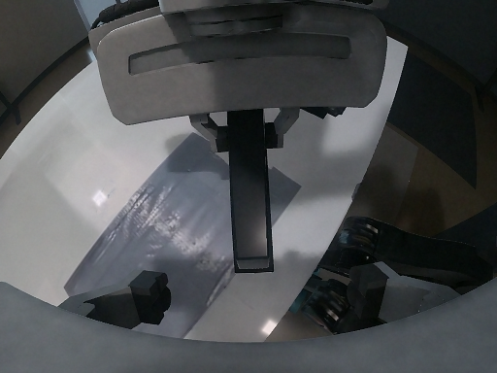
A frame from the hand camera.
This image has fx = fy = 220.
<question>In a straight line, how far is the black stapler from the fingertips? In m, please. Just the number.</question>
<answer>0.076</answer>
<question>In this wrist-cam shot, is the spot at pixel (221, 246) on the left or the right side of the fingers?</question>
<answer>left</answer>
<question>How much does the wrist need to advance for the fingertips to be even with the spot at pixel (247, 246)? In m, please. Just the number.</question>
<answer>0.066</answer>
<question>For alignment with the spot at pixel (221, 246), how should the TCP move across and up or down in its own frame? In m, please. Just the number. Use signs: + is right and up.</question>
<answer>-0.042, -0.047</answer>
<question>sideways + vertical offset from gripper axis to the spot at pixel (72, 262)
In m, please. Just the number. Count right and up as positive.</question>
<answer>-0.272, -0.088</answer>
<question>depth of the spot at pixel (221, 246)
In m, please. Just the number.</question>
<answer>0.260</answer>
